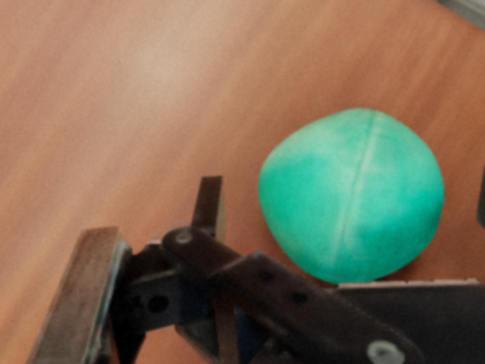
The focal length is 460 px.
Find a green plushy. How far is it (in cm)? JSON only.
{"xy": [380, 203], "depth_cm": 13.8}
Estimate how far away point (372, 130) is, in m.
0.147
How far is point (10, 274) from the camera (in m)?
0.206
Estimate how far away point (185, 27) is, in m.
0.205
